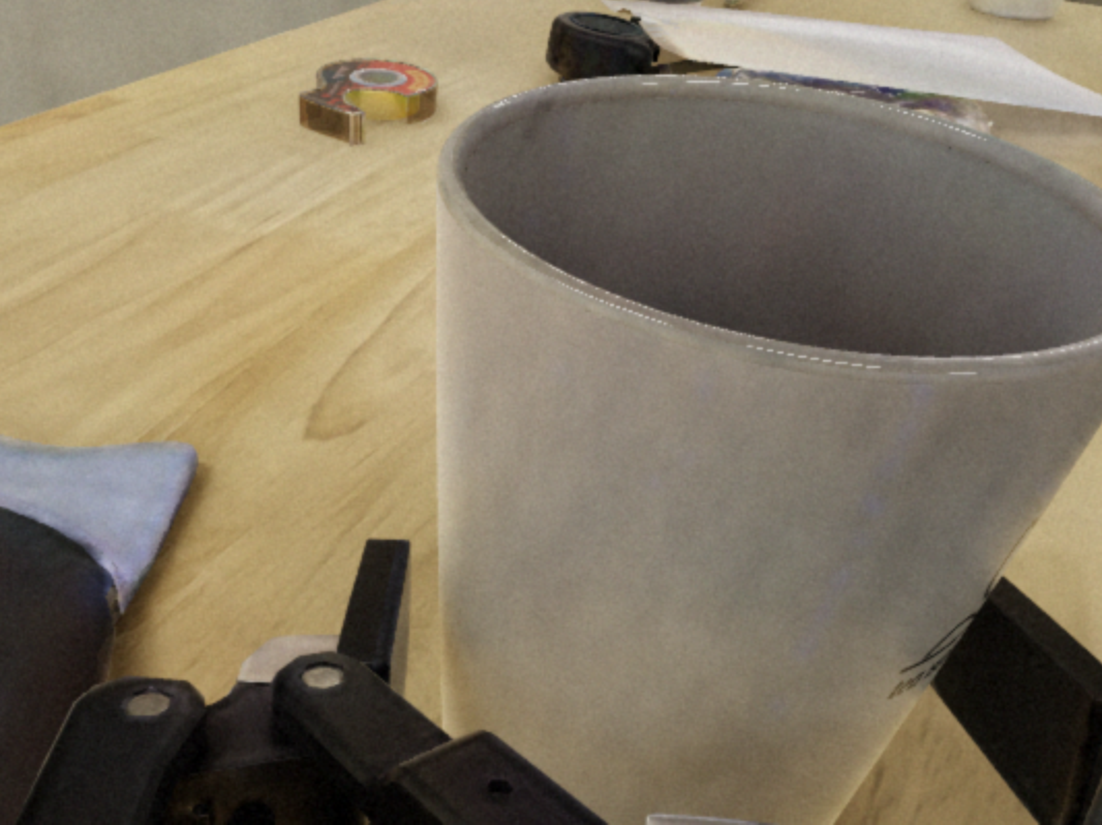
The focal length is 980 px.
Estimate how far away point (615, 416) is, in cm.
9.7
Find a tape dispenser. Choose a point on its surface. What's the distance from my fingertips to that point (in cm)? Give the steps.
Where the fingertips would meet: at (661, 572), depth ≈ 16.9 cm
Tape dispenser: at (346, 85), depth ≈ 49.2 cm
Ahead = object depth − fingertip depth = 49.2 − 16.9 = 32.3 cm
Right of the fingertips ≈ -9.2 cm
Down from the fingertips ≈ -19.2 cm
Straight-line distance = √(ahead² + right² + down²) = √(32.3² + (-9.2)² + (-19.2)²) = 38.7 cm
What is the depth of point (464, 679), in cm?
14.7
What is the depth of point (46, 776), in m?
0.093
